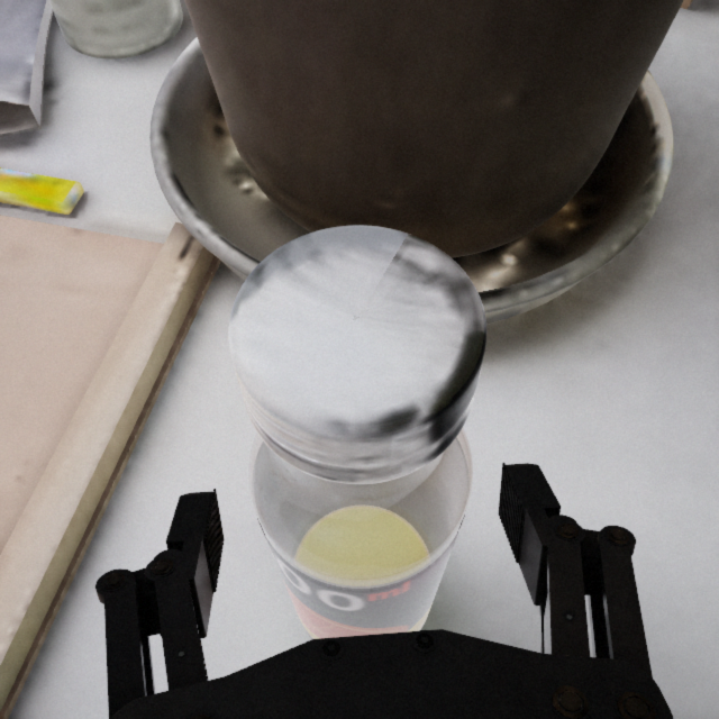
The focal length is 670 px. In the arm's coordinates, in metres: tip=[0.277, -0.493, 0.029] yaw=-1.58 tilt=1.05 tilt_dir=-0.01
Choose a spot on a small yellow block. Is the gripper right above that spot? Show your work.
Small yellow block: at (38, 198)
Spot straight below the gripper: (362, 570)
Offset right in the image ≈ -0.161 m
Offset up in the image ≈ 0.227 m
Image right, in the arm's axes = (cos(yaw), sin(yaw)) = (cos(-1.58), sin(-1.58)) = (-0.009, -1.000)
Image up, in the arm's axes = (-sin(yaw), cos(yaw)) = (1.000, -0.009)
Move = offset right × image right + offset up × image up = -0.161 × (-0.009, -1.000) + 0.227 × (1.000, -0.009) = (0.228, 0.159) m
New position = tip + move = (0.277, -0.493) + (0.228, 0.159) = (0.505, -0.334) m
Length of the move = √(0.228² + 0.159²) = 0.278 m
Lined up (within 0.02 m)? 0.278 ≥ 0.02, so no
